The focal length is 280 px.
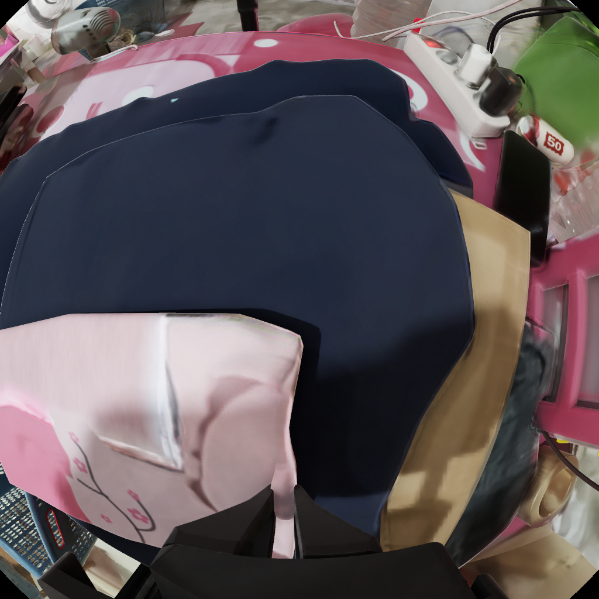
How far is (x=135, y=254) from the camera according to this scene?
14.8cm

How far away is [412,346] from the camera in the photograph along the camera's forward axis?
147mm

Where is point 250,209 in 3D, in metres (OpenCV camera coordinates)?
(-0.028, -0.051, 0.151)

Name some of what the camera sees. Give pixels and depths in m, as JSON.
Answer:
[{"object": "electrical accessory", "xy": [482, 97], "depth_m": 0.210}, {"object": "small appliance", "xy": [103, 52], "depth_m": 0.347}]

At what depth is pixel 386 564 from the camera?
0.040 meters

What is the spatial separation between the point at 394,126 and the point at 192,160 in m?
0.144

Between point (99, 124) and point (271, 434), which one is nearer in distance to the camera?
point (271, 434)

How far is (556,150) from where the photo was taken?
202 millimetres

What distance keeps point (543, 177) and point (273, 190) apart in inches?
12.23

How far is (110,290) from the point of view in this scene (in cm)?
14.8

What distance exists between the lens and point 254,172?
153 mm

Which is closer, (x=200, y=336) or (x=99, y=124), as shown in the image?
(x=200, y=336)

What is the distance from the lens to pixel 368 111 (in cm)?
17.0

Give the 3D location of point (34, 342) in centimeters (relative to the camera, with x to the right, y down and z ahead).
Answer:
(-19.7, 3.2, 13.8)

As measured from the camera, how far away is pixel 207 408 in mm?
122

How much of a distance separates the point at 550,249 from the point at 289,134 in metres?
0.270

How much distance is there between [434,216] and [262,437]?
0.526 feet
